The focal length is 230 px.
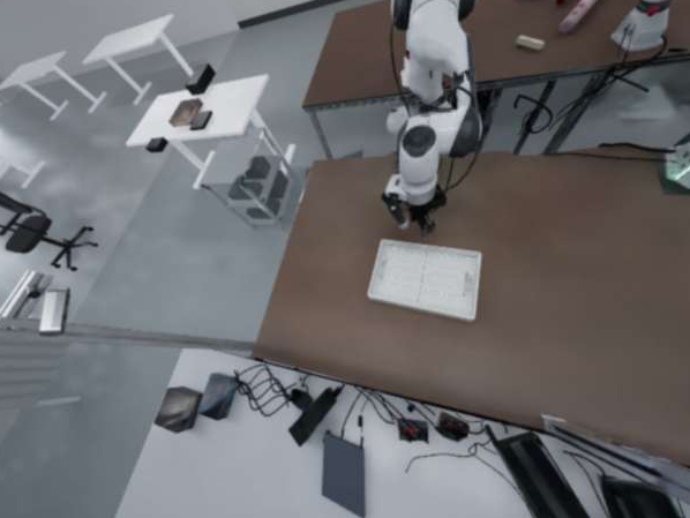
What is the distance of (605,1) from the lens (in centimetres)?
137.0

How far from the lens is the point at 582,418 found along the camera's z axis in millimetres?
702

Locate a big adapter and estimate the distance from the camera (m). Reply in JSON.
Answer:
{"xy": [316, 414], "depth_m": 0.850}

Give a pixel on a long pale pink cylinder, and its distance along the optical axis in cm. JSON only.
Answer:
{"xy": [586, 6], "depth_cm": 131.3}

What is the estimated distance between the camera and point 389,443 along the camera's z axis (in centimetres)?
80.1

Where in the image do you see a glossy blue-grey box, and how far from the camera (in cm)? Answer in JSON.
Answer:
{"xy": [215, 402], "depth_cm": 96.3}

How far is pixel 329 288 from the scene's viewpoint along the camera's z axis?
1.101 m

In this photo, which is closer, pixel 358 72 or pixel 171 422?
pixel 171 422

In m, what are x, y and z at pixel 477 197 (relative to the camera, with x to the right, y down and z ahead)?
(0.630, -0.287, 1.090)

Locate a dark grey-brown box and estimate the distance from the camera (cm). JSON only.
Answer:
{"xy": [180, 406], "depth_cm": 97.4}

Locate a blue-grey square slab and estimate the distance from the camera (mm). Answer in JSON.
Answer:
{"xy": [340, 477], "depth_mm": 778}

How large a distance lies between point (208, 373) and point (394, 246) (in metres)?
1.073

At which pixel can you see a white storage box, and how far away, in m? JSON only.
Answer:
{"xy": [422, 279], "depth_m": 0.971}

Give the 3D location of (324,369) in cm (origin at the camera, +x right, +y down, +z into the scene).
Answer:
(-8.3, 46.9, 95.1)

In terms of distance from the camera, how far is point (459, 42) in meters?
0.508

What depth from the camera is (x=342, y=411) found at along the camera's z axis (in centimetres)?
88.0

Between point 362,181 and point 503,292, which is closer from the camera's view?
point 503,292

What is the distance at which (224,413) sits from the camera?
960 millimetres

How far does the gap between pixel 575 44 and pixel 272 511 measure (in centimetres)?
267.1

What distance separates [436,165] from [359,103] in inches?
56.91

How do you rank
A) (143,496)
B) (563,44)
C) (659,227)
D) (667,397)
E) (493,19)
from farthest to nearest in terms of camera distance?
(493,19) > (563,44) > (143,496) > (659,227) > (667,397)

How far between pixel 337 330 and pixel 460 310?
20.30 inches

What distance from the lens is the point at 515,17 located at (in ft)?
4.979
